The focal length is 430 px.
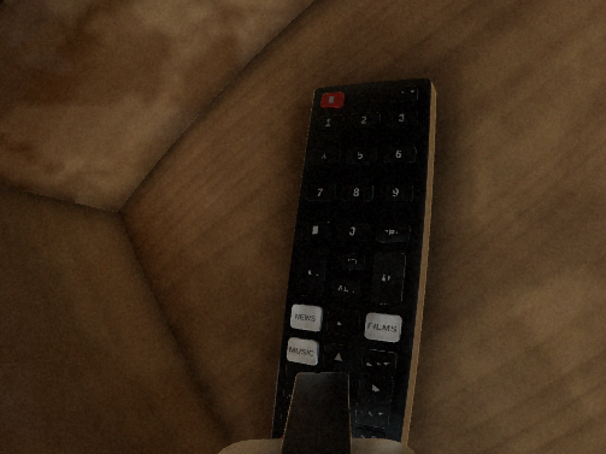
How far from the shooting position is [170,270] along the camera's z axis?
0.189 meters

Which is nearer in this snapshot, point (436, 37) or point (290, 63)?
point (436, 37)

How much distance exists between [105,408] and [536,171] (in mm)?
162

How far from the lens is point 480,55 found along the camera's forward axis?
13.8 cm

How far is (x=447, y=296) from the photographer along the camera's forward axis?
131 millimetres

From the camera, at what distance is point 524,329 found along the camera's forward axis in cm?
11.7

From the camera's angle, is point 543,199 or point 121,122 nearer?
point 543,199

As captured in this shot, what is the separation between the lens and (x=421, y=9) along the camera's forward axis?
15.2 cm

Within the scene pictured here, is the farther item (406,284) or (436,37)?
(436,37)

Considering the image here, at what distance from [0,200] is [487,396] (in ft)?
0.647

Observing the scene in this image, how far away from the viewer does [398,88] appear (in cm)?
12.9

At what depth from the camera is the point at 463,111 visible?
138 mm

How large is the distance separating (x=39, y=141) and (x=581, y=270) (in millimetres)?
203

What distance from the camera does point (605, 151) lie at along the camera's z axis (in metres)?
0.113

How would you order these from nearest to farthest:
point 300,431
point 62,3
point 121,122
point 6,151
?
point 300,431 → point 62,3 → point 6,151 → point 121,122

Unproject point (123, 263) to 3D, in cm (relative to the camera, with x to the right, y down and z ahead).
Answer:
(-8.4, 1.6, 19.1)

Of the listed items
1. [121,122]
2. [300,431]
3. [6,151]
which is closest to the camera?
[300,431]

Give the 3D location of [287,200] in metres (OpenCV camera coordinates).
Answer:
(-0.006, -0.010, 0.165)

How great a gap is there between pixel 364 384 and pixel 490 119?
0.095 meters

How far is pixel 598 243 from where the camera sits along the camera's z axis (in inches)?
4.34

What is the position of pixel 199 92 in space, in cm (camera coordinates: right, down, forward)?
(-4.7, -6.1, 18.5)

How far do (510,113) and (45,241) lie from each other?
183mm

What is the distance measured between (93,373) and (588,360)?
0.163 meters
